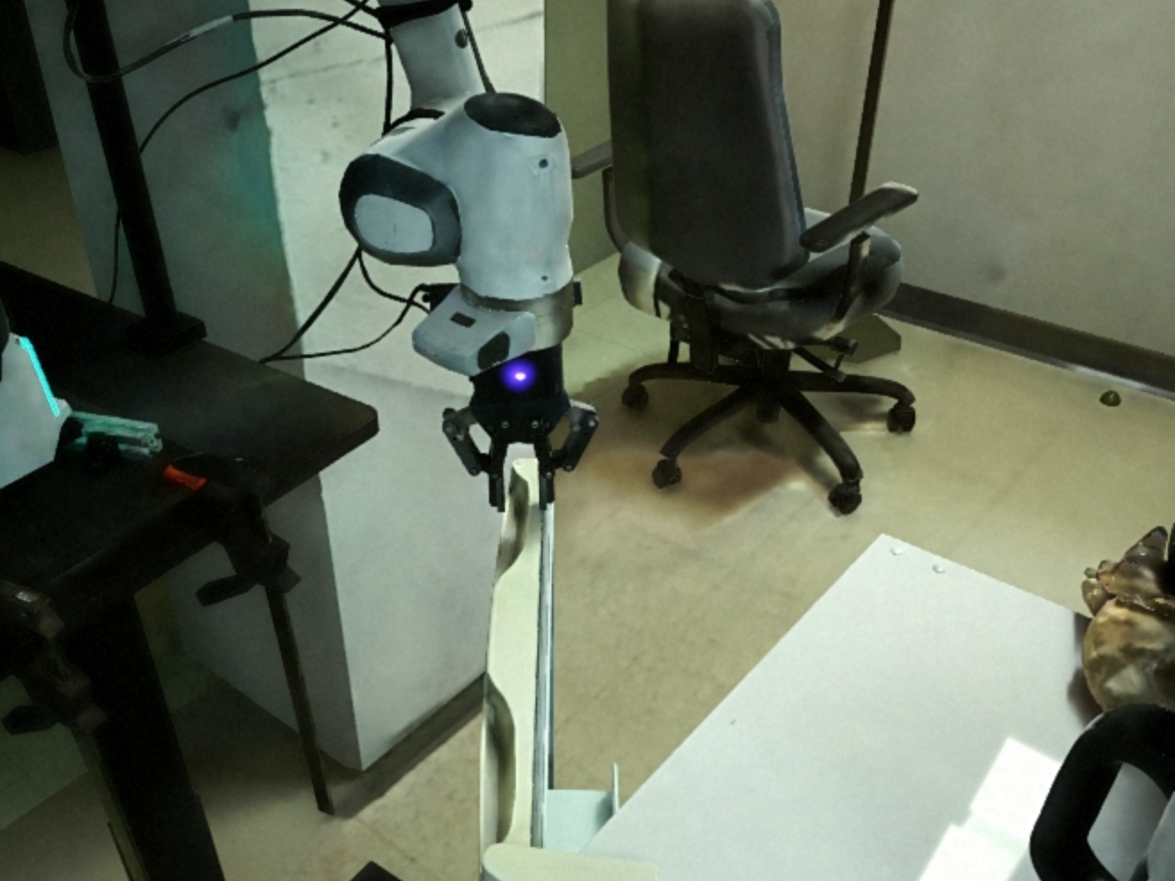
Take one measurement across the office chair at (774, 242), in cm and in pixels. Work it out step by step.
Actual size: about 57.3 cm
Opposite edges: (610, 240), (898, 245)
Size in pixels = sqrt((898 - 610)^2 + (245 - 240)^2) = 288 px
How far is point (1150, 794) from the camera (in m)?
0.73
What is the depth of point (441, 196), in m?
0.81
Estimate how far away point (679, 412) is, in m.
2.72
